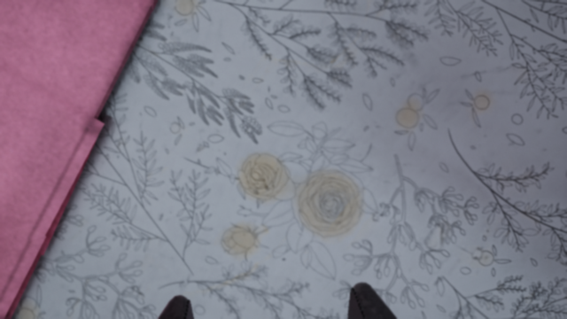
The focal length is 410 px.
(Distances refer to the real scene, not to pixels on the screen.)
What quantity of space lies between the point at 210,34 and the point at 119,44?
0.050 meters

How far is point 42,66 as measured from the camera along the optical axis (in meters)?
0.222

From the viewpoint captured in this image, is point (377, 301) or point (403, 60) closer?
point (377, 301)

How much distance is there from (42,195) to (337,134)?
0.551 ft

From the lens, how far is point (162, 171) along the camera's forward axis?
23.3 cm

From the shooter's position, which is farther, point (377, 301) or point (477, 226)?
point (477, 226)

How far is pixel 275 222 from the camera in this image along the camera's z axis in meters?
0.235

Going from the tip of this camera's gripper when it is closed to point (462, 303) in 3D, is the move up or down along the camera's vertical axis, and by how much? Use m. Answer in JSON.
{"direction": "down", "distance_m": 0.047}

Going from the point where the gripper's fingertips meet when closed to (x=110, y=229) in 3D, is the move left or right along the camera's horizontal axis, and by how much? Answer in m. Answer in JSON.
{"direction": "left", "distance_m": 0.097}

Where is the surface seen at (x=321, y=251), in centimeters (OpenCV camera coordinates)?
(2.2, 5.3, 23.6)

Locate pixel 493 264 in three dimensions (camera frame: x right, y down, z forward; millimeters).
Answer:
(123, 61, 237)

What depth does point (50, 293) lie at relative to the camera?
23.9 cm

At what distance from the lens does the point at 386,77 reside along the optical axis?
0.228m

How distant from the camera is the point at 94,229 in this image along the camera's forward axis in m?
0.236

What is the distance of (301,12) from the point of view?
8.87 inches

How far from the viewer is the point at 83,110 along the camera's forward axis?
0.733 feet

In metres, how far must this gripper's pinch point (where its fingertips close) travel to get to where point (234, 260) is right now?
0.141

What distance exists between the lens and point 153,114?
0.230 m

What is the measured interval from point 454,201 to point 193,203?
0.492ft

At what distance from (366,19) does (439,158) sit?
8.9 cm

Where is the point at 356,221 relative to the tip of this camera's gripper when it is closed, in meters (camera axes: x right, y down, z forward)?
(0.045, -0.001, 0.134)

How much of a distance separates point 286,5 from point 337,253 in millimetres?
144

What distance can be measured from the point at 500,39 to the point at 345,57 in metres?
0.087

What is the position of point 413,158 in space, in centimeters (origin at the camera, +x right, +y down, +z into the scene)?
(7.4, -0.1, 23.2)

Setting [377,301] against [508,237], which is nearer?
[377,301]
